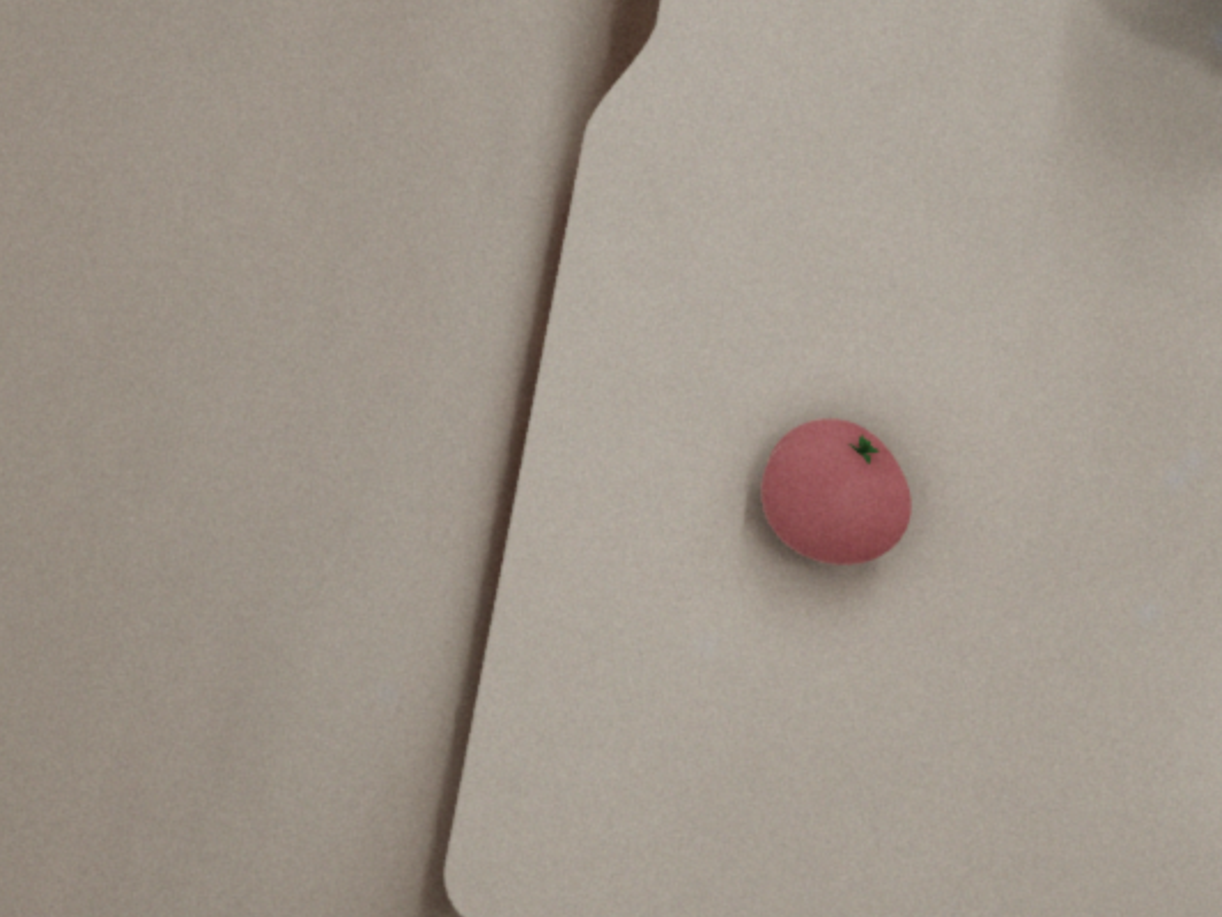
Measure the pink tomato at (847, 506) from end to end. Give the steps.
Actual span ≈ 7.1 cm
Edges: (779, 439), (890, 549)
Apparent span = sqrt((890 - 779)^2 + (549 - 439)^2) = 156 px
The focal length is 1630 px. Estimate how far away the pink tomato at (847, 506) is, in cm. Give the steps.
Depth = focal length * actual span / apparent span = 1630 * 7.1 / 156 = 74.2 cm
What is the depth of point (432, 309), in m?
0.631
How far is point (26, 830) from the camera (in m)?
0.365
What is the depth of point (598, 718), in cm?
75.1
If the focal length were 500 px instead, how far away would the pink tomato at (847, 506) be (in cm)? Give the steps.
Depth = focal length * actual span / apparent span = 500 * 7.1 / 156 = 22.8 cm
